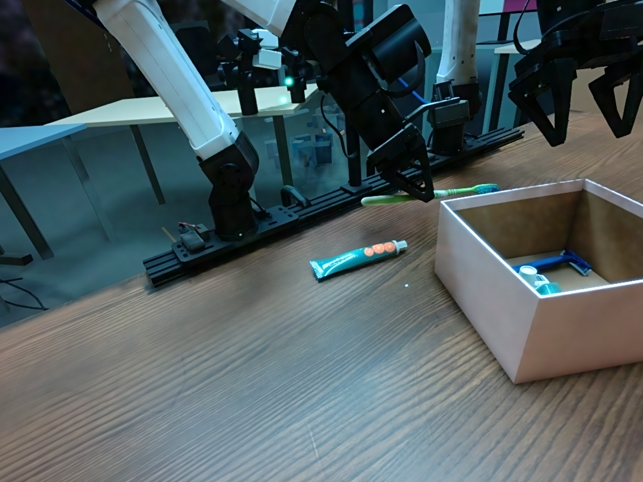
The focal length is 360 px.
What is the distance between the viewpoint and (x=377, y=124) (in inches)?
18.28

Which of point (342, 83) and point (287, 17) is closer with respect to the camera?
point (287, 17)

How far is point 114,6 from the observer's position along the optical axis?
0.40 m

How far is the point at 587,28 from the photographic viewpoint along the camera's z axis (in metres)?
0.36

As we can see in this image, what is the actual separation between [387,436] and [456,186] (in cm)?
53.7

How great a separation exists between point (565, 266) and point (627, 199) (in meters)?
0.11

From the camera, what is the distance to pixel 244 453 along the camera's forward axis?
298 millimetres

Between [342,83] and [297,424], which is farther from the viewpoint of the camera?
[342,83]

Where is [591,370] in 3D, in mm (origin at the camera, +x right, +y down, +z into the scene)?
(252, 122, 338)

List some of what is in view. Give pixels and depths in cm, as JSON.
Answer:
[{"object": "blue razor", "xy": [539, 265], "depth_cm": 45.4}]

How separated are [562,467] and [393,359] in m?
0.15

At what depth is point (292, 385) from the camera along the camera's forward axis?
0.35 m

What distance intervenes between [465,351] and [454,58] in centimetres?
54.4

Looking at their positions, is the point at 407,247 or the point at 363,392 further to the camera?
the point at 407,247

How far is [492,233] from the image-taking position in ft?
1.54

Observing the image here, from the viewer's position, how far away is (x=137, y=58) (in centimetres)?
43.2

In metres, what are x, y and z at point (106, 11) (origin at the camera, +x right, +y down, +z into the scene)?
(-0.234, -0.250, 0.401)

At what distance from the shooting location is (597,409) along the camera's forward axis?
0.30 metres
